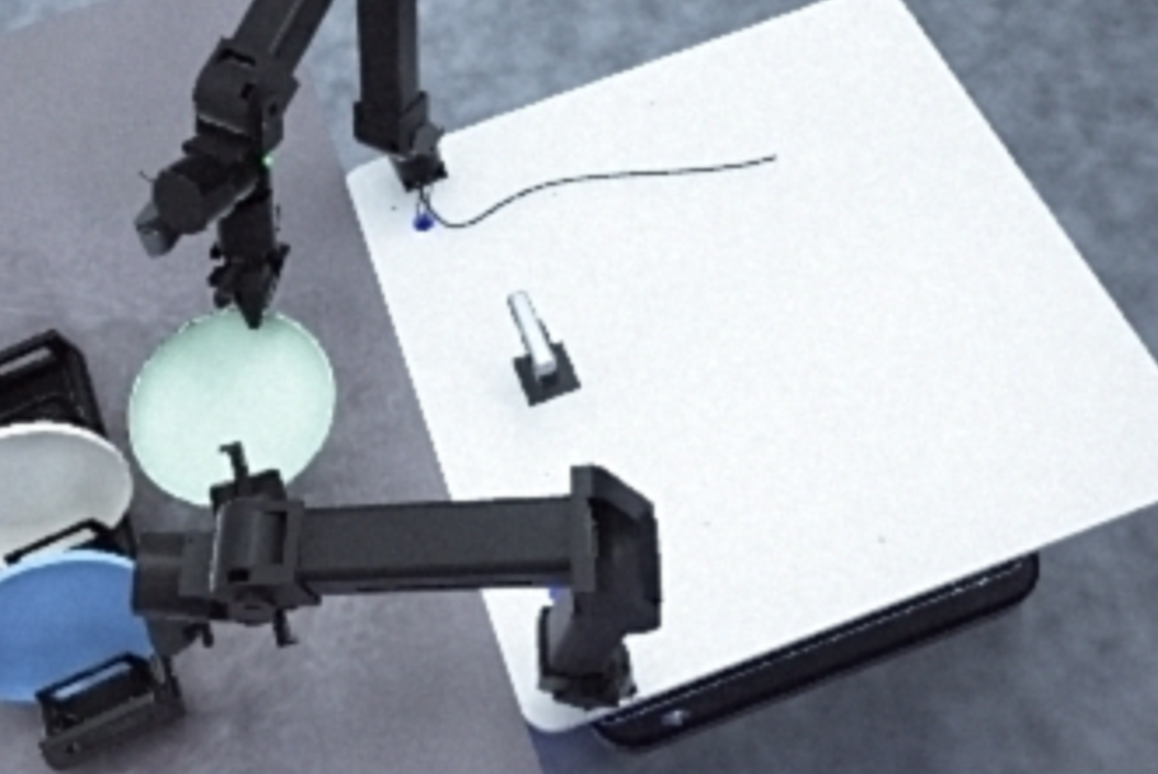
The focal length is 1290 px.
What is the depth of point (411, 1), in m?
1.322
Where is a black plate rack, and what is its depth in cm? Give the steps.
Pixel: (141, 684)
Endpoints: (45, 733), (174, 675)
Size in the image = √((174 − 45)² + (733 − 675)²) = 141 px
True size ≈ 13.2 cm
Distance = focal length × true size / size in the image = 1290 × 13.2 / 141 = 120.8 cm
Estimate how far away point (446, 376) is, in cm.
140.4
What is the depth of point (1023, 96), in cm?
237.0
